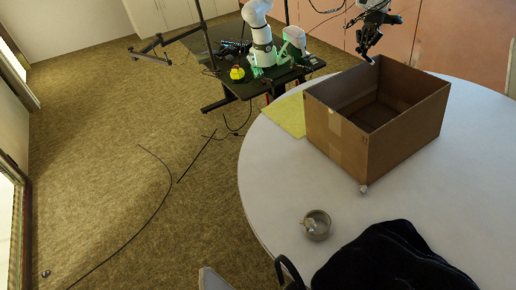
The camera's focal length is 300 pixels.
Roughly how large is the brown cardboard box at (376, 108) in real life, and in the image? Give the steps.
Actual size ~ 54.9 cm
Endpoints: (319, 149), (427, 72)
Apparent size = sqrt((427 - 319)**2 + (149 - 72)**2) = 133 px
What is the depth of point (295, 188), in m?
1.17
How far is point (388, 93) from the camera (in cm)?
144.9
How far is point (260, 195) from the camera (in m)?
1.16
